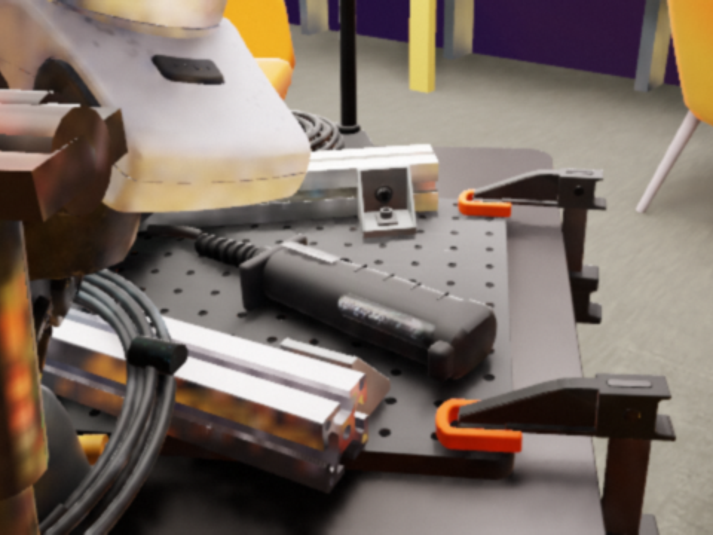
Which sits closer to the camera, the spot at (138,430) or the spot at (52,385), in this frame?
The spot at (138,430).
how far apart the black handheld controller seen at (394,317) and the spot at (241,480)
11.5cm.
Tell me the distance between the camera and the black handheld controller seen at (394,317).
42.5cm.
